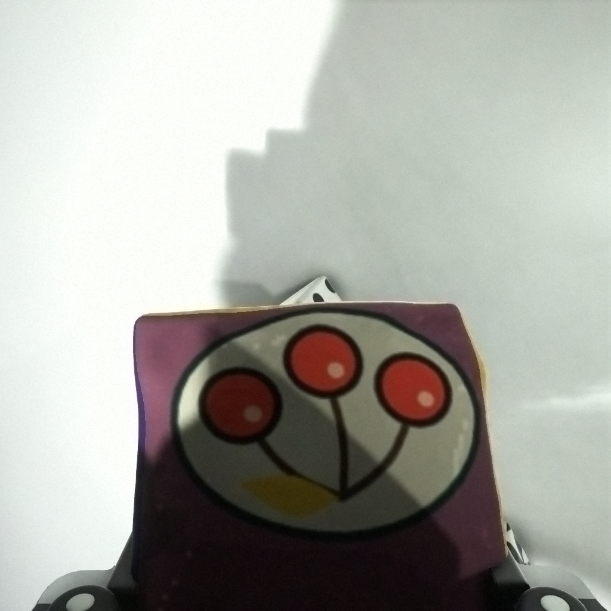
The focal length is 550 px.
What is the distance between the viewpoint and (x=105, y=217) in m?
0.336

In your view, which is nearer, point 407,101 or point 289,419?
point 289,419

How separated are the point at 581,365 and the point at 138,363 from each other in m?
0.229

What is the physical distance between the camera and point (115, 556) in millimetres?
465

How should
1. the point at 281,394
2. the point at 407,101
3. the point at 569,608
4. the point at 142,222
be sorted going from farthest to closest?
the point at 142,222 → the point at 407,101 → the point at 281,394 → the point at 569,608

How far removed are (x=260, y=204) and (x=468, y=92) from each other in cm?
11.7

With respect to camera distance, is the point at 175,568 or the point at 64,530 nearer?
the point at 175,568

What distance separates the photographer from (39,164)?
33.8 cm

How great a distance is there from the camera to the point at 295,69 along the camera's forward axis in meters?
0.264

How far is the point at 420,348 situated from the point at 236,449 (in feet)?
0.147

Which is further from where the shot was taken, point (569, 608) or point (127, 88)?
point (127, 88)

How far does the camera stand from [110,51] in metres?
0.294

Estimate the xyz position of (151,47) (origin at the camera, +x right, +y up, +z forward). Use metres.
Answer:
(-0.080, 0.134, 0.285)

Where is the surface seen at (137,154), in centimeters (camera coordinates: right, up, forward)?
(-9.5, 8.6, 31.2)

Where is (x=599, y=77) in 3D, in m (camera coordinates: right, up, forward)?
(0.120, 0.093, 0.224)

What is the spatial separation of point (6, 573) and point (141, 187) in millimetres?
443

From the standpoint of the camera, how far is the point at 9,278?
0.384 metres

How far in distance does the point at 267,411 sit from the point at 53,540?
47.0 centimetres

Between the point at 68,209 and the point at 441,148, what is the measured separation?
22.9 centimetres

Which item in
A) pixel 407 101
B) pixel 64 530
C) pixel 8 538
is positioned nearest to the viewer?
pixel 407 101

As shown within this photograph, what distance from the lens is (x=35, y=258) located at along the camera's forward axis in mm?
369

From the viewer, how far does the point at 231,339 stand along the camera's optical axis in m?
0.121

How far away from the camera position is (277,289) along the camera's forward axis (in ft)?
1.028
